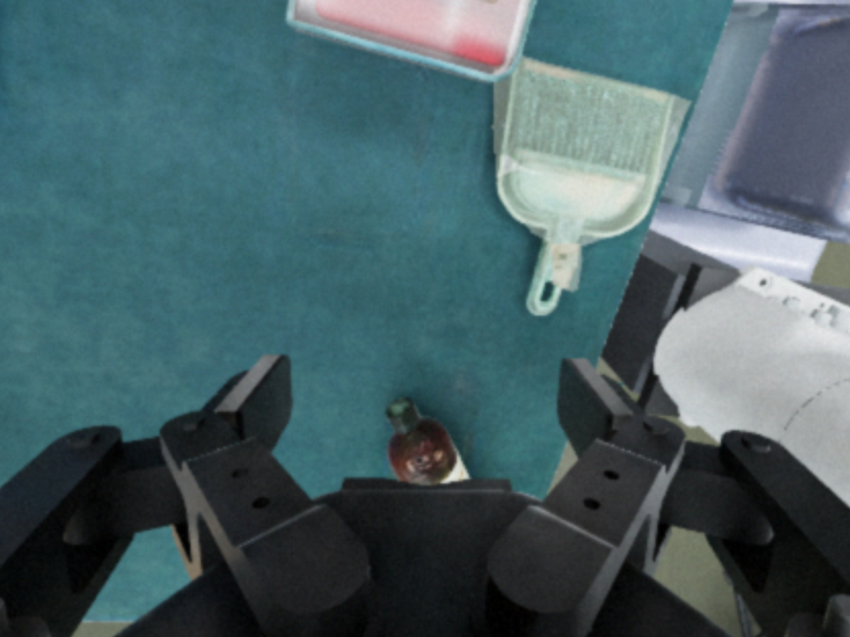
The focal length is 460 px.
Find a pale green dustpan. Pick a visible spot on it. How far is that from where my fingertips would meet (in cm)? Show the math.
Where the fingertips would meet: pixel (426, 377), depth ≈ 15.1 cm
Pale green dustpan: pixel (570, 148), depth ≈ 37.2 cm
Forward = object depth − fingertip depth = 37.2 − 15.1 = 22.1 cm
Right of the fingertips ≈ 11.2 cm
Down from the fingertips ≈ -13.5 cm
Total distance = √(forward² + right² + down²) = √(22.1² + 11.2² + (-13.5)²) = 28.2 cm
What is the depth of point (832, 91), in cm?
45.5
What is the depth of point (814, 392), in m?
0.337
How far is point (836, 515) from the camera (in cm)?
7.6
